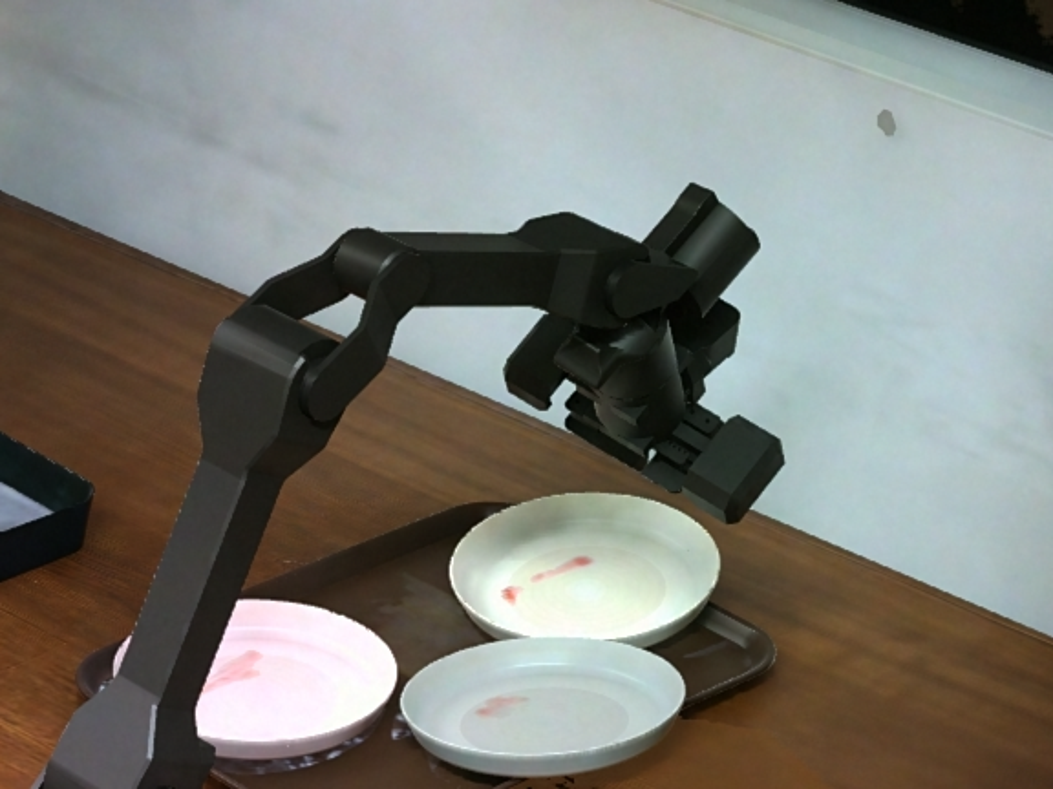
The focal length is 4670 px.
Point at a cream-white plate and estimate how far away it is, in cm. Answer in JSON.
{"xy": [595, 541], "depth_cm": 325.2}
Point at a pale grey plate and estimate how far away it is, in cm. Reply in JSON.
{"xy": [540, 713], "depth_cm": 304.8}
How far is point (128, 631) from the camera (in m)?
3.14
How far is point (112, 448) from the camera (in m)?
3.38
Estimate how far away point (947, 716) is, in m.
3.10
